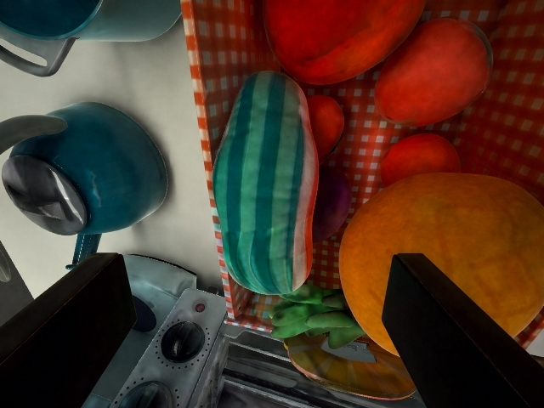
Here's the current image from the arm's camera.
- lens-to-red plush toy at (x=429, y=72) distance: 12.7 centimetres.
- 3D distance between the red plush toy at (x=429, y=72) and the spot at pixel (x=422, y=138): 4.6 centimetres.
- the kettle lid at (x=44, y=189) to the spot at pixel (x=163, y=200) straight line: 9.7 centimetres.
- est. distance the spot at pixel (x=91, y=58) to the teal kettle at (x=129, y=185): 11.2 centimetres.
- the spot at pixel (x=436, y=39) distance from lens: 12.6 centimetres.
